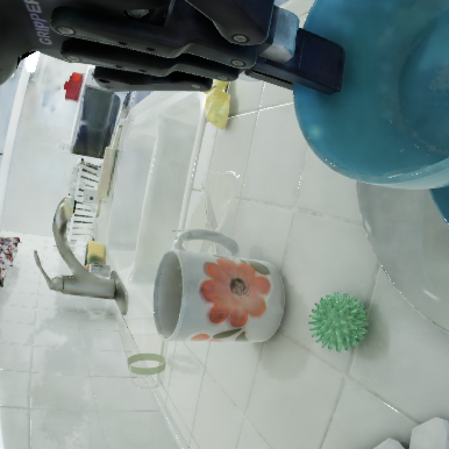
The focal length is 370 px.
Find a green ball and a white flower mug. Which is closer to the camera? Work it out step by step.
Green ball: pixel (333, 329), depth ≈ 23.4 cm
White flower mug: pixel (242, 293), depth ≈ 31.4 cm
Comparison: 23.4 < 31.4
Answer: green ball
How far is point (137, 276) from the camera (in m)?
0.940
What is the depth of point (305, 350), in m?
0.302
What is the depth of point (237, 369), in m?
0.393
